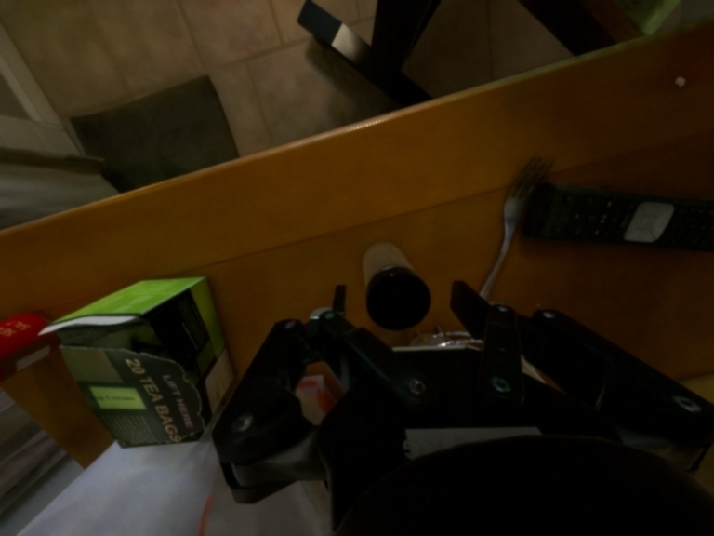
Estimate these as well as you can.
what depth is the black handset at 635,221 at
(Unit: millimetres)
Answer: Approximately 211mm.
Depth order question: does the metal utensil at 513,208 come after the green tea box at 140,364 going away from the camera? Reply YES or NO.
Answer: YES.
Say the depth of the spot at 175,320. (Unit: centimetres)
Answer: Approximately 20.0cm.
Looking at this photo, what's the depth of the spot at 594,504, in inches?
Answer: Approximately 1.1in.
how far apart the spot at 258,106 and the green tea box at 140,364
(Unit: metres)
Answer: Approximately 1.086m.
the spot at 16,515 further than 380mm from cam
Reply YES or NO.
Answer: YES.
